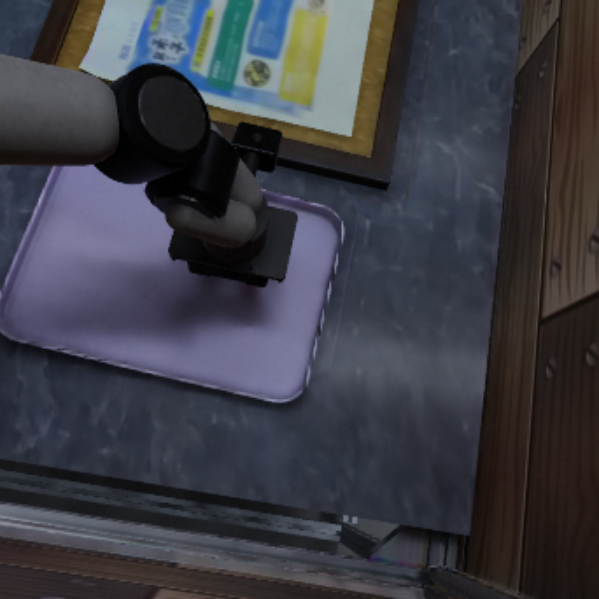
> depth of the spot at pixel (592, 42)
55.9 centimetres
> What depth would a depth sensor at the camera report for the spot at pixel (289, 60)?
71.3 centimetres
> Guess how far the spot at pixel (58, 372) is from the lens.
61.6 centimetres
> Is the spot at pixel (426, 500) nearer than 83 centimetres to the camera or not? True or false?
True
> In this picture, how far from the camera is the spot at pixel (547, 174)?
60.7 centimetres
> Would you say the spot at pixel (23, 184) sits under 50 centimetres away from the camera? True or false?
False
